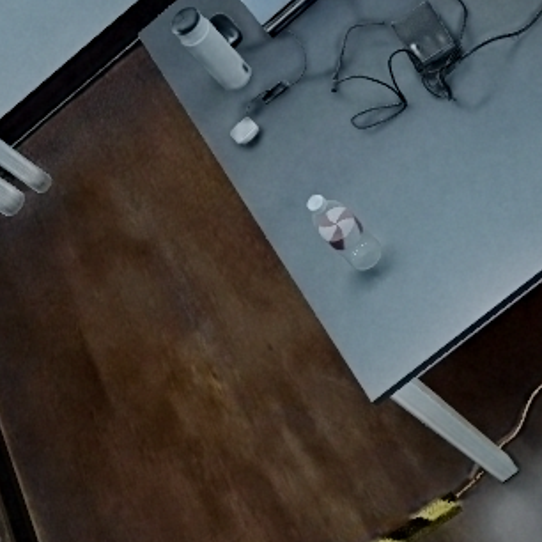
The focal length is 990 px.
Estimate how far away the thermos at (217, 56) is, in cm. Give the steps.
Physical size ≈ 22.0 cm
Endpoints: (177, 12), (243, 86)
Size in the image = √((243 − 177)² + (86 − 12)²) = 99 px
Depth = focal length × physical size / size in the image = 990 × 22.0 / 99 = 220.0 cm
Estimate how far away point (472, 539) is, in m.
2.39
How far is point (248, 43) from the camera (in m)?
2.25
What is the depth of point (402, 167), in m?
1.93
